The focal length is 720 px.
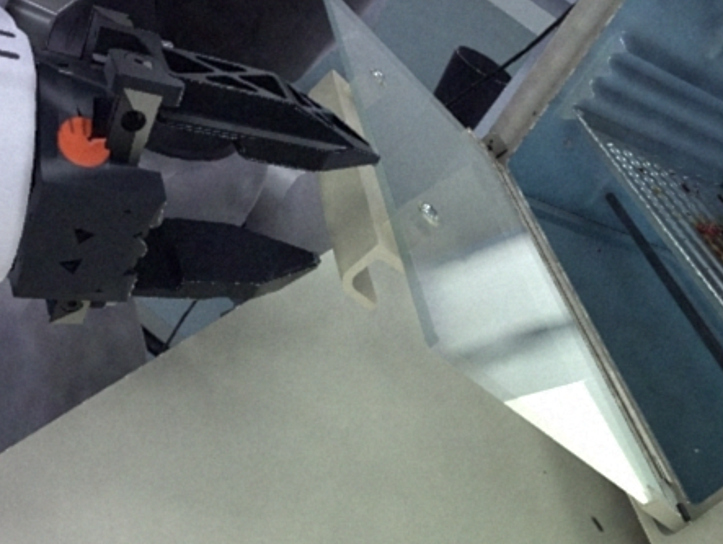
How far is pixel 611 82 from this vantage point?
399 millimetres

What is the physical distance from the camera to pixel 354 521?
0.754ft

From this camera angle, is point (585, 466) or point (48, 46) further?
point (585, 466)

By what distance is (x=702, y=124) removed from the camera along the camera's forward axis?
426mm

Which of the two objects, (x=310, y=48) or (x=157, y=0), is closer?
(x=157, y=0)

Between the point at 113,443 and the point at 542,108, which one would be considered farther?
the point at 542,108

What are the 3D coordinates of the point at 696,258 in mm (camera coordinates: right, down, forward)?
(151, -6, 334)

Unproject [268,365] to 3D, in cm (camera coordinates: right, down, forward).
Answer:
(-3.4, 3.4, 26.3)

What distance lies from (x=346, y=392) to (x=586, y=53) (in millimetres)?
233

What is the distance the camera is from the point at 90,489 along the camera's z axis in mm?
194

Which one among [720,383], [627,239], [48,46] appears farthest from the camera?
[627,239]

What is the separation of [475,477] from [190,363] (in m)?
0.115

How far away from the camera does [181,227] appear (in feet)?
0.749

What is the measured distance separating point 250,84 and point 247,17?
0.571 feet

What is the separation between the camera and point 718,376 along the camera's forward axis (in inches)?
15.50

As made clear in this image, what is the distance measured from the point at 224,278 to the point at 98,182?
6.6 cm

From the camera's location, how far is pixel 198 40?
0.344 metres

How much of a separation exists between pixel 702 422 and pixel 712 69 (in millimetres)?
194

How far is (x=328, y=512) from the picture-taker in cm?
22.8

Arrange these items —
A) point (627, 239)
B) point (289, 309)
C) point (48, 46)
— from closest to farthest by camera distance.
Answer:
point (48, 46) < point (289, 309) < point (627, 239)

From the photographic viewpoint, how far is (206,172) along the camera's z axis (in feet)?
1.474

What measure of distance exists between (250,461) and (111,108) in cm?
11.9

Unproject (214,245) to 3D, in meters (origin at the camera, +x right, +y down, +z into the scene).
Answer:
(-0.047, -0.008, 0.229)
